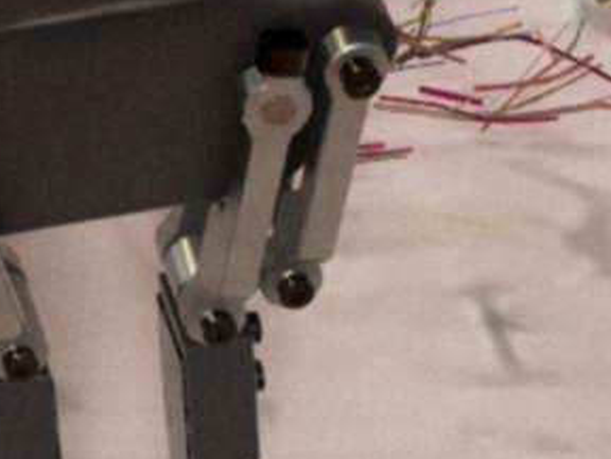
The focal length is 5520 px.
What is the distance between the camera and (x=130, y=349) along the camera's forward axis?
3.210ft

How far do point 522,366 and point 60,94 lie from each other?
16.7 cm

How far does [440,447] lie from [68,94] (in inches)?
5.93

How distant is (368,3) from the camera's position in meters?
0.832

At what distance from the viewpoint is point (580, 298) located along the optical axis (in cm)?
98.4

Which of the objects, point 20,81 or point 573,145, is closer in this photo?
point 20,81

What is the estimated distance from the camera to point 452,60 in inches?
40.86

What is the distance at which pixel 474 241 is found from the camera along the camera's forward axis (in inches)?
39.30

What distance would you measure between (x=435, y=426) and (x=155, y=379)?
0.168 ft

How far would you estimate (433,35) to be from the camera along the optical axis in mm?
1047

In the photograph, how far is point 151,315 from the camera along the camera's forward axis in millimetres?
985

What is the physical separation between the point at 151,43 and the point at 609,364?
0.561 feet

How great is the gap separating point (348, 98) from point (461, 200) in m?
0.176

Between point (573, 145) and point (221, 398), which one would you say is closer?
point (221, 398)

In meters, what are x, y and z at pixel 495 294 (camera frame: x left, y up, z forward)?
(-0.034, -0.012, 0.986)

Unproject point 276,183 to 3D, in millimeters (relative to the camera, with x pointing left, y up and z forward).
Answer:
(4, 7, 840)

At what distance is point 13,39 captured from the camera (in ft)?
2.687

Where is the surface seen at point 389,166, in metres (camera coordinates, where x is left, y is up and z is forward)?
(-0.015, 0.012, 1.016)

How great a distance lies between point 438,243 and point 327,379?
4.2cm

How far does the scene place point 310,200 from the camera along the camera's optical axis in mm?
843
